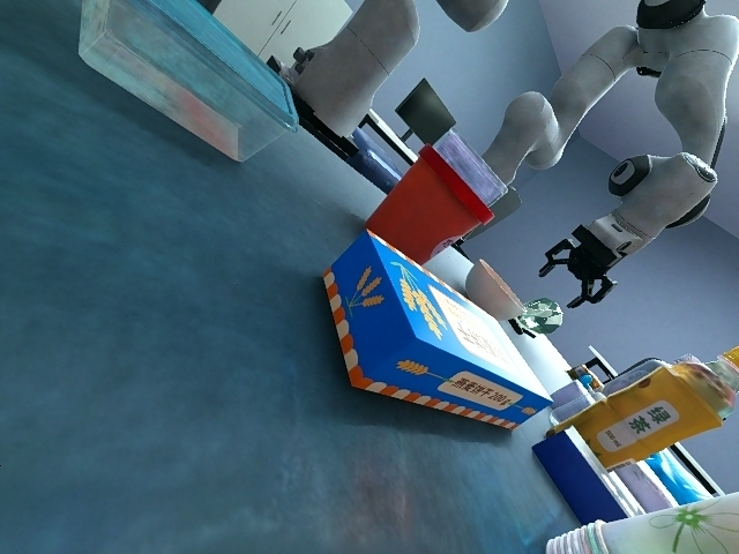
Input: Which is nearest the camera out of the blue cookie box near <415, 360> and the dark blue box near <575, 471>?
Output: The blue cookie box.
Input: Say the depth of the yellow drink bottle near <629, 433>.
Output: Roughly 33.6 centimeters.
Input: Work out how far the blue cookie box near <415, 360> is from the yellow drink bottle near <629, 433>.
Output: Roughly 29.3 centimeters.
